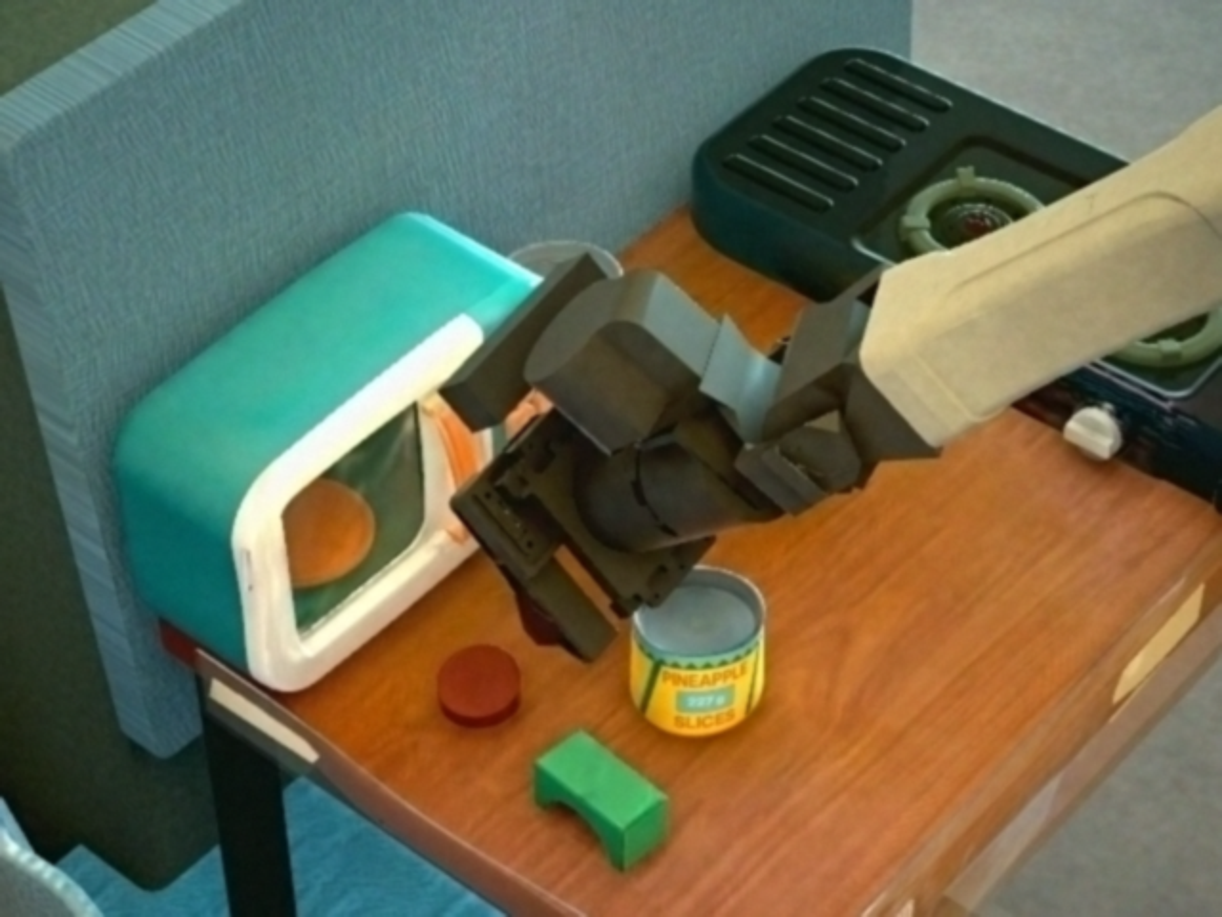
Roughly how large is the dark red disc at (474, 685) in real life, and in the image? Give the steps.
Actual size ≈ 4.1 cm
Endpoints: (437, 685), (522, 685)
Size in pixels = 522 - 437 = 85 px
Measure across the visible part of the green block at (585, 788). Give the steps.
Actual size ≈ 6.7 cm
Endpoints: (543, 754), (656, 844)
Size in pixels = sqrt((656 - 543)^2 + (844 - 754)^2) = 144 px
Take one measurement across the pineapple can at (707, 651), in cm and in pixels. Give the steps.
Actual size ≈ 6.3 cm
Endpoints: (632, 649), (763, 653)
Size in pixels = sqrt((763 - 632)^2 + (653 - 649)^2) = 131 px
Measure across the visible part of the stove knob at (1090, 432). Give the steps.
Actual size ≈ 2.9 cm
Endpoints: (1074, 416), (1113, 454)
Size in pixels = sqrt((1113 - 1074)^2 + (454 - 416)^2) = 54 px
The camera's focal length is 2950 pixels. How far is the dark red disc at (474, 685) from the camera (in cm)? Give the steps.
Depth = focal length * actual size / size in pixels = 2950 * 4.1 / 85 = 142.3 cm
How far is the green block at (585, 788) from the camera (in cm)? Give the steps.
Depth = focal length * actual size / size in pixels = 2950 * 6.7 / 144 = 137.3 cm
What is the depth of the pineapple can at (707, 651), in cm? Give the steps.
Depth = focal length * actual size / size in pixels = 2950 * 6.3 / 131 = 141.9 cm
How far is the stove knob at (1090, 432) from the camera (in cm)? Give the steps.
Depth = focal length * actual size / size in pixels = 2950 * 2.9 / 54 = 158.4 cm
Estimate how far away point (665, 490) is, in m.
1.264
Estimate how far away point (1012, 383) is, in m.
1.167
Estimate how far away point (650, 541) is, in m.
1.306
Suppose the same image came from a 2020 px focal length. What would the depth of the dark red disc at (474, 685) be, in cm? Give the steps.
Depth = focal length * actual size / size in pixels = 2020 * 4.1 / 85 = 97.4 cm
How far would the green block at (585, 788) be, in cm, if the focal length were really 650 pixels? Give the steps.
Depth = focal length * actual size / size in pixels = 650 * 6.7 / 144 = 30.2 cm
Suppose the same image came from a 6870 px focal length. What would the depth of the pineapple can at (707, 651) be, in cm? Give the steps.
Depth = focal length * actual size / size in pixels = 6870 * 6.3 / 131 = 330.4 cm
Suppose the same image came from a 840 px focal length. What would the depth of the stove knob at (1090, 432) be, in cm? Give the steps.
Depth = focal length * actual size / size in pixels = 840 * 2.9 / 54 = 45.1 cm
